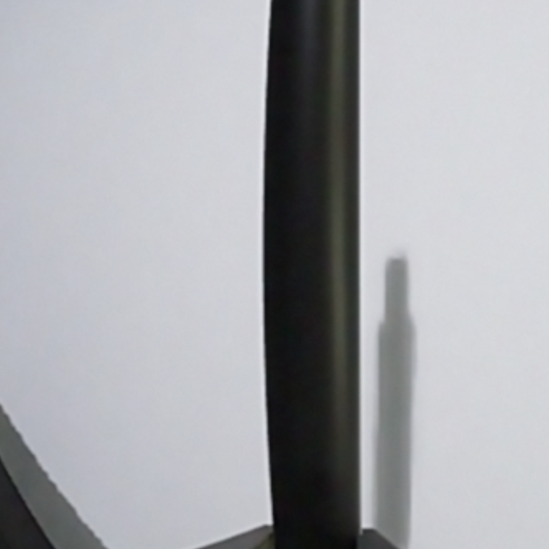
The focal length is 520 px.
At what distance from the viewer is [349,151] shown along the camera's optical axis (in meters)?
0.060

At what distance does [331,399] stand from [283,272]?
16mm

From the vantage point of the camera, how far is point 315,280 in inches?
2.35

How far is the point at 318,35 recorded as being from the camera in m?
0.058

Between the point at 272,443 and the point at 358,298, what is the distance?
22 millimetres

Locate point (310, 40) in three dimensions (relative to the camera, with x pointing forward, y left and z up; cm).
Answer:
(5.8, -0.4, 2.8)

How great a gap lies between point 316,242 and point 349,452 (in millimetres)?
27

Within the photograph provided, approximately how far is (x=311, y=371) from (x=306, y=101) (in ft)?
0.104

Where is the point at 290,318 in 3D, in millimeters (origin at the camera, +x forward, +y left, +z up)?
(61, -2, -5)

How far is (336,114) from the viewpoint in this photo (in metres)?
0.059

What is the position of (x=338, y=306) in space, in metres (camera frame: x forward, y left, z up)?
(0.061, -0.007, -0.004)

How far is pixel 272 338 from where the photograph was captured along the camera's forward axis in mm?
63

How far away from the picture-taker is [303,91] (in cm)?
5.8

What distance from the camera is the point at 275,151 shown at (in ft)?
0.199

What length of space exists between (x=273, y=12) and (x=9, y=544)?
0.855ft

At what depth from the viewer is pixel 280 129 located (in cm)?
6.0

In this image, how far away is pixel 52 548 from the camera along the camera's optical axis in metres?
0.170

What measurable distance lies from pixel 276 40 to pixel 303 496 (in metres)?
0.057
